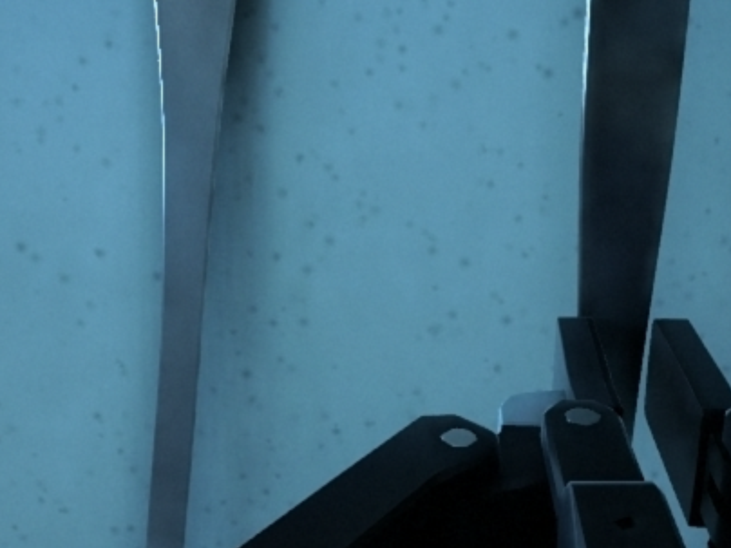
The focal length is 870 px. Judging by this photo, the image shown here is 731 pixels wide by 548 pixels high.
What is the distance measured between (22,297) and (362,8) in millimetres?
113

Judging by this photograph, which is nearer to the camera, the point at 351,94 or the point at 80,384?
the point at 351,94

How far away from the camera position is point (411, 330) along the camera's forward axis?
0.727 ft

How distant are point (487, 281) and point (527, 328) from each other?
0.016 meters

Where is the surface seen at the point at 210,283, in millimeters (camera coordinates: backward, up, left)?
(-224, -2, 38)

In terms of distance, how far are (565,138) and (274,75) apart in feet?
0.232

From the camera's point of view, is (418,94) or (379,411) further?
(379,411)

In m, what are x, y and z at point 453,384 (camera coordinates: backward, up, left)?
(-0.225, -0.029, -0.023)

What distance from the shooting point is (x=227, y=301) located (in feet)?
0.737

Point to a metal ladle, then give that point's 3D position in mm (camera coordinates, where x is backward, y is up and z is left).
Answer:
[617,201], at (-155, 13, -46)

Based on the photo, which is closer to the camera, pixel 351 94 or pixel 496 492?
pixel 496 492

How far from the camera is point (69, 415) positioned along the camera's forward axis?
23.9 centimetres

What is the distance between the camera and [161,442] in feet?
0.727

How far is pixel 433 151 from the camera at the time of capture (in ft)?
0.680

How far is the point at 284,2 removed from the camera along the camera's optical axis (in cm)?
20.0

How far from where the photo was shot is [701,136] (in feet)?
0.653

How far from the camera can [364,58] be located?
20.2 cm

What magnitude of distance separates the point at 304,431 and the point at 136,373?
46 millimetres
